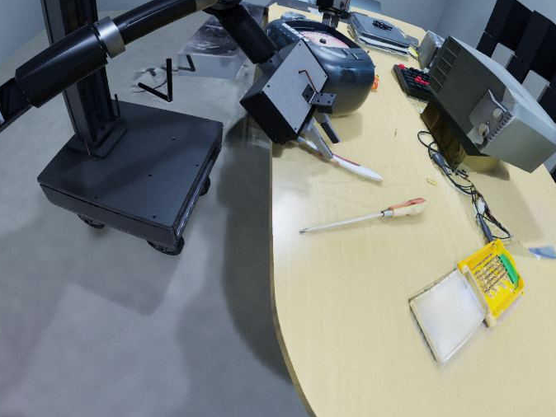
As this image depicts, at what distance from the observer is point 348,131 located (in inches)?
22.29

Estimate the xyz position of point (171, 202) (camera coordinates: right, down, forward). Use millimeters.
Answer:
(-314, -16, 835)

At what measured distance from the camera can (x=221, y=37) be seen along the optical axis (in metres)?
1.931

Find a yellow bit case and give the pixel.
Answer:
(501, 283)

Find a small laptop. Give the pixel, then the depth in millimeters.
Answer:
(382, 36), 871 millimeters

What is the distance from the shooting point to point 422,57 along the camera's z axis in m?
0.921

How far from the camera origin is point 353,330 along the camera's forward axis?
334 millimetres

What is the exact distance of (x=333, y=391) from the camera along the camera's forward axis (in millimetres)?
286

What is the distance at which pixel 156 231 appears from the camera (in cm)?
82.0

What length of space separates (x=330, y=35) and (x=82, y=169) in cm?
85.6

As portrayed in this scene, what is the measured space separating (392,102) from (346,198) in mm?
386

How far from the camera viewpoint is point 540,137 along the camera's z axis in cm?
41.9

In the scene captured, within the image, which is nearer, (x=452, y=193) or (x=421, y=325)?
(x=421, y=325)

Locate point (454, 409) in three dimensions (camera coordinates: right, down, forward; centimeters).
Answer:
(24.0, 26.6, 28.2)

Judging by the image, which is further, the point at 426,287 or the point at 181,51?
the point at 181,51

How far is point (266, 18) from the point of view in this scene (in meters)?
1.166

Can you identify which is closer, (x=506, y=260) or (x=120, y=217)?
(x=506, y=260)

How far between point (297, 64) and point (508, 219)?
0.549 metres

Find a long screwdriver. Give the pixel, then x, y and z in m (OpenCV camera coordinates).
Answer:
(420, 203), at (0.233, -0.003, 0.448)

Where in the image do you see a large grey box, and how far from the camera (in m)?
[468,81], 0.486 m

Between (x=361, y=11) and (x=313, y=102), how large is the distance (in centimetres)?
132.0
